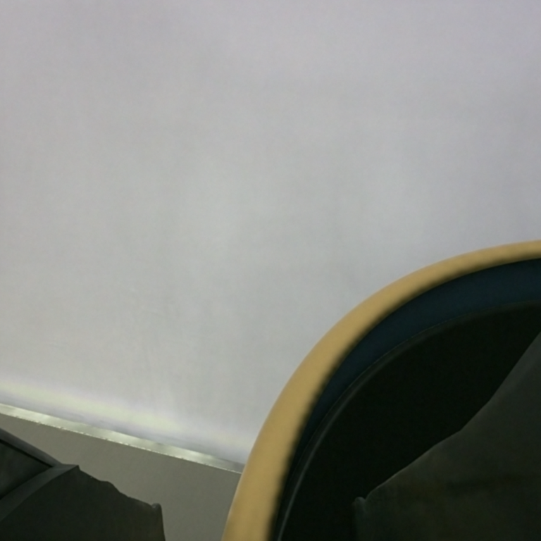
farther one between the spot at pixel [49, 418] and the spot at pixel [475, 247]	The spot at pixel [49, 418]
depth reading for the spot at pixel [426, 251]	284 mm
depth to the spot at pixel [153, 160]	306 mm
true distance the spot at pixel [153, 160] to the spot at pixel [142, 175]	14 mm
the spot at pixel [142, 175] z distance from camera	313 mm
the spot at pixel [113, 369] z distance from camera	416 mm
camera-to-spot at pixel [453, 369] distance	148 mm
